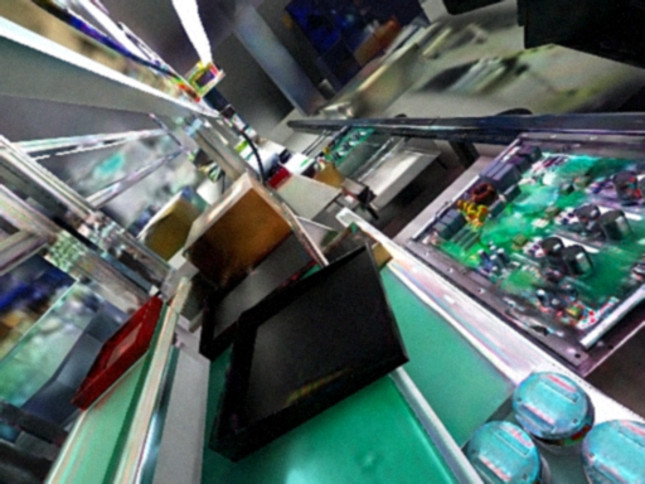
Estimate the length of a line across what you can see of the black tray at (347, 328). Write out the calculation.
Physical size ~ 19.2 cm
Edge pixels: (219, 399), (389, 299)
Size in pixels = sqrt((389 - 219)**2 + (399 - 299)**2) = 197 px
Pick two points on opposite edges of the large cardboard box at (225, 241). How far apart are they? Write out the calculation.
Physical size ~ 20.3 cm
Edge pixels: (197, 268), (272, 197)
Size in pixels = sqrt((272 - 197)**2 + (268 - 197)**2) = 103 px
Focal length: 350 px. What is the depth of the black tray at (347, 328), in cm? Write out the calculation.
Depth = focal length * physical size / size in pixels = 350 * 19.2 / 197 = 34.1 cm
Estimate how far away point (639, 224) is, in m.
0.419
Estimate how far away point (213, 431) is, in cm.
31.1
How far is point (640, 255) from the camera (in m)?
0.394
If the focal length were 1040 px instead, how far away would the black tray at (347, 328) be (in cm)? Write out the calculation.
Depth = focal length * physical size / size in pixels = 1040 * 19.2 / 197 = 101.4 cm
